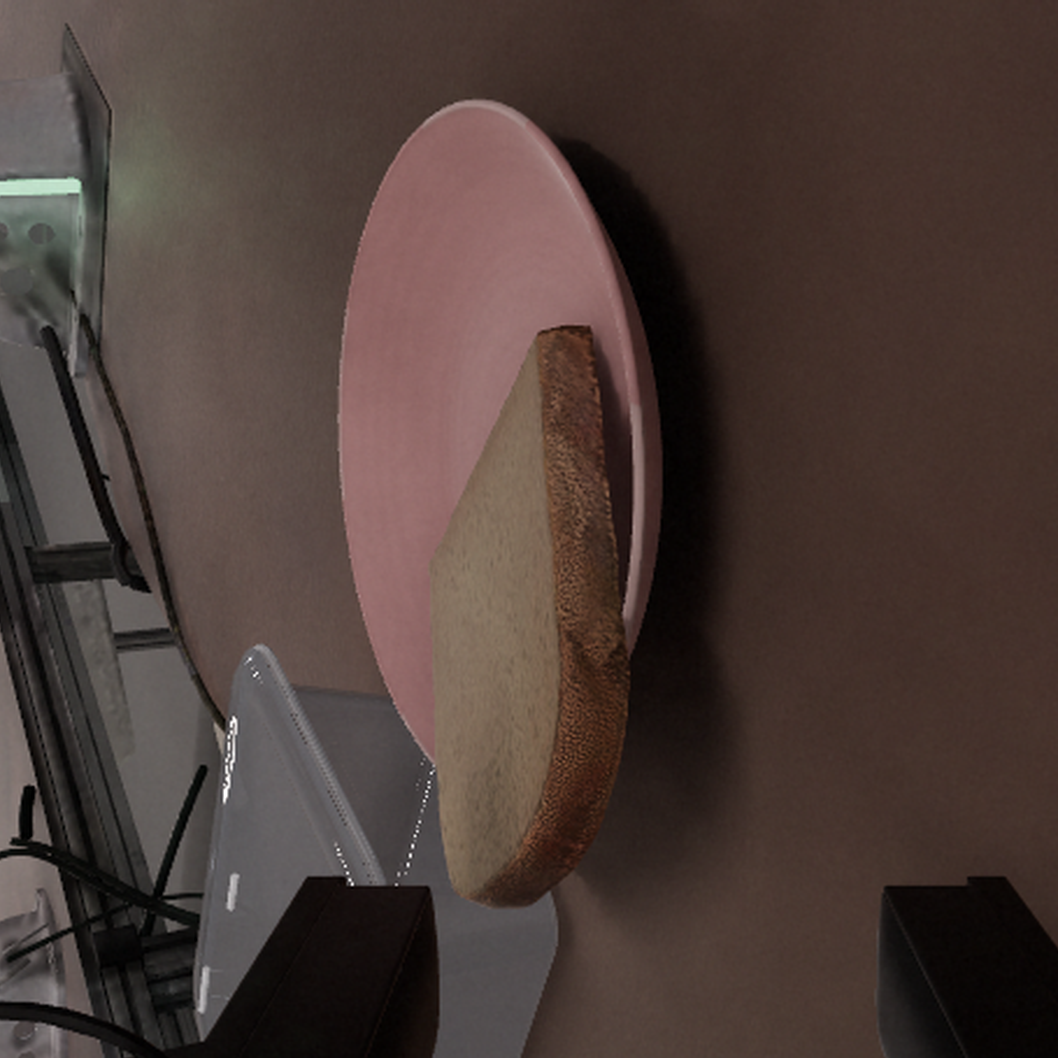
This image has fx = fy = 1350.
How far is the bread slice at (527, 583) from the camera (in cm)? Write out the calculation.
Real span ≈ 14.5 cm
Edge pixels: (519, 370), (539, 899)
Apparent span = √((539 - 519)² + (899 - 370)²) = 529 px
Depth = focal length · real span / apparent span = 1350 · 14.5 / 529 = 37.0 cm
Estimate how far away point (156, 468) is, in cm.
85.9
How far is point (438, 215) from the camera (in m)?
0.429
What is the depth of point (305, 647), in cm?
62.6
